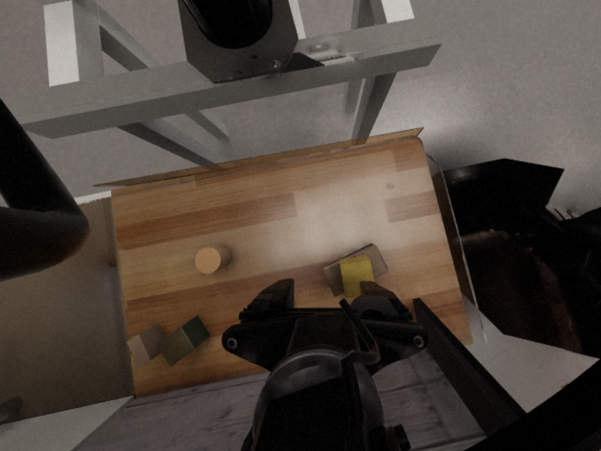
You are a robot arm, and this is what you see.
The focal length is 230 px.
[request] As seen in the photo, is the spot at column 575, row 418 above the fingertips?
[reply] No.
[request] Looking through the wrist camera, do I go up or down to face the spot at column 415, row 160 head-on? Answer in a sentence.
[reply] Move the hand up.
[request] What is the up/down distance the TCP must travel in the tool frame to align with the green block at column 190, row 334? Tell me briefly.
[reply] Looks like 6.4cm down.
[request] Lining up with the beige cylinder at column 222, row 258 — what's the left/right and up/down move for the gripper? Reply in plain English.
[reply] Needs 11.5cm left and 1.5cm up to point at the beige cylinder at column 222, row 258.
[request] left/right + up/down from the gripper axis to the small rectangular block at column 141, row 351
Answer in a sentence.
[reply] Move the gripper 19.2cm left and 7.9cm down.
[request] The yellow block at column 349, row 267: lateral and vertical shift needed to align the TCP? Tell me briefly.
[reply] 2.0cm right and 1.5cm up, roughly.
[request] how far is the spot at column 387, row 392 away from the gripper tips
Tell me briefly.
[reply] About 10.7cm from the spot at column 387, row 392.
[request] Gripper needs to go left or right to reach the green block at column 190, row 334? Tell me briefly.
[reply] Confirmed: left.
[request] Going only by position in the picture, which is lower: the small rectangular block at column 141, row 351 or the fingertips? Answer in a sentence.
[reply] The small rectangular block at column 141, row 351 is lower in the picture.
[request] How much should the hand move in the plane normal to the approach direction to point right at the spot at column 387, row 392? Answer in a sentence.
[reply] To center the spot at column 387, row 392 on the tool axis, the gripper moves 5.1cm right and 9.0cm down.
